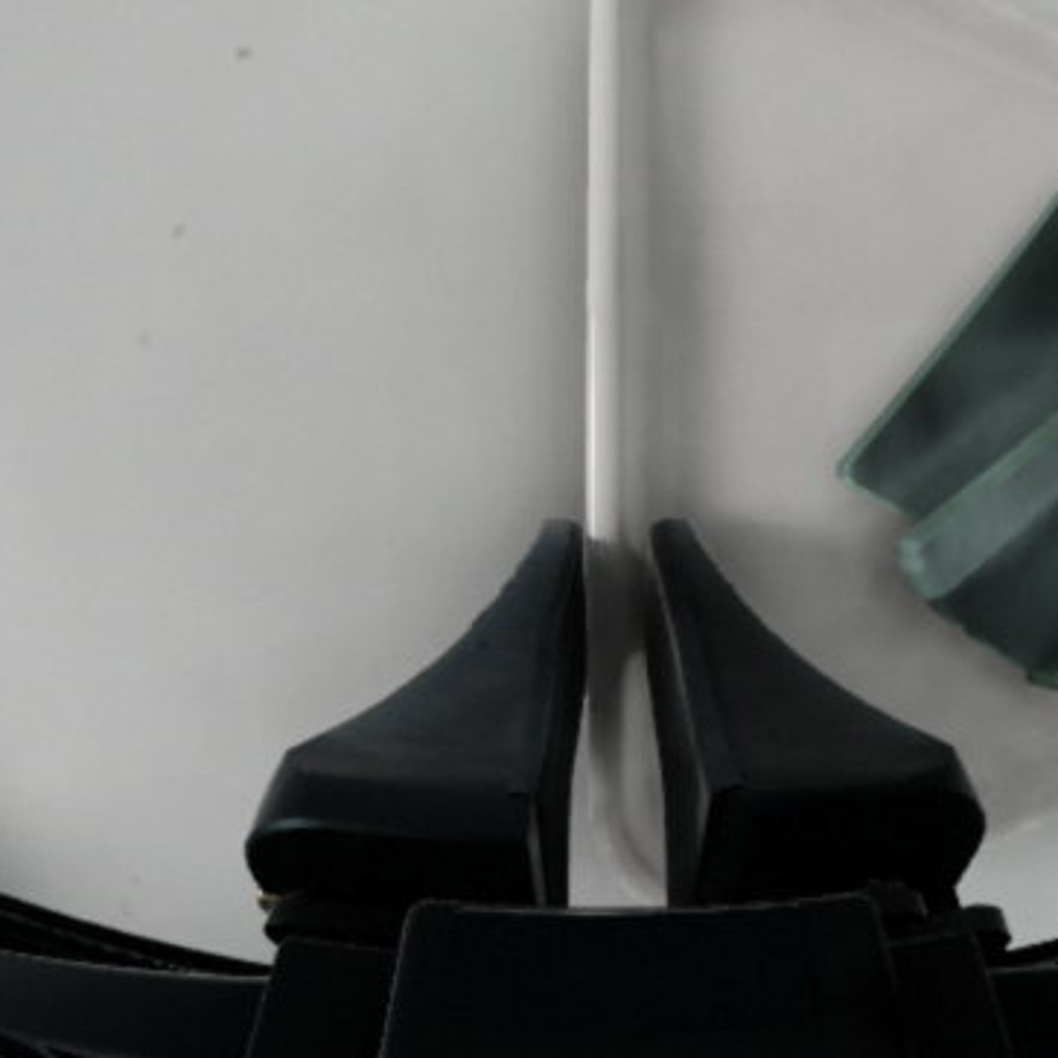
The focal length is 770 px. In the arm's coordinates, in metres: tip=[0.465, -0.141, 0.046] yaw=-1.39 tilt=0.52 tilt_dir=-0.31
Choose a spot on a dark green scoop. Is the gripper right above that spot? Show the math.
Dark green scoop: pixel (1012, 485)
Spot straight below the gripper: (592, 557)
Error right in the image ≈ 0.076 m
Error up in the image ≈ 0.013 m
Image right, in the arm's axes = (cos(yaw), sin(yaw)) = (cos(-1.39), sin(-1.39)) = (0.180, -0.984)
Image up, in the arm's axes = (-sin(yaw), cos(yaw)) = (0.984, 0.180)
Move = error right · image right + error up · image up = 0.076 · (0.180, -0.984) + 0.013 · (0.984, 0.180) = (0.026, -0.072) m
New position = tip + move = (0.465, -0.141) + (0.026, -0.072) = (0.491, -0.213) m
Length of the move = √(0.026² + (-0.072)²) = 0.077 m
Lined up (within 0.02 m)? 0.077 ≥ 0.02, so no
